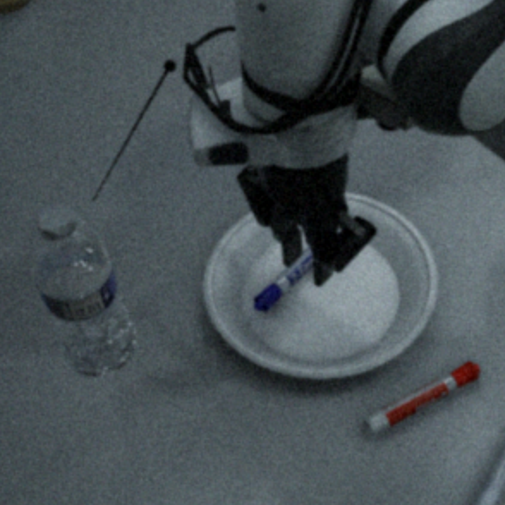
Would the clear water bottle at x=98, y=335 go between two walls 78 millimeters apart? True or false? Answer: true
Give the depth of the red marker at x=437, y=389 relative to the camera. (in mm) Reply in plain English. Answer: The depth is 926 millimeters.
